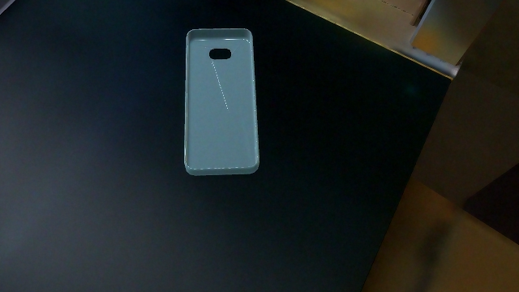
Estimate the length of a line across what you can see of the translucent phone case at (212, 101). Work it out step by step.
Real size ≈ 5.9 cm
Edges: (184, 102), (256, 100)
Apparent size = √((256 - 184)² + (102 - 100)²) = 72 px
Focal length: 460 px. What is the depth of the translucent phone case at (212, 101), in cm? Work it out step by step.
Depth = focal length · real size / apparent size = 460 · 5.9 / 72 = 37.7 cm
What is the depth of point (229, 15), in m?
0.441
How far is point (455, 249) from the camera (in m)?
0.468
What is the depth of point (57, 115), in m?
0.389
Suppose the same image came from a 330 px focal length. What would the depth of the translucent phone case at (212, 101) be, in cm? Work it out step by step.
Depth = focal length · real size / apparent size = 330 · 5.9 / 72 = 27.0 cm
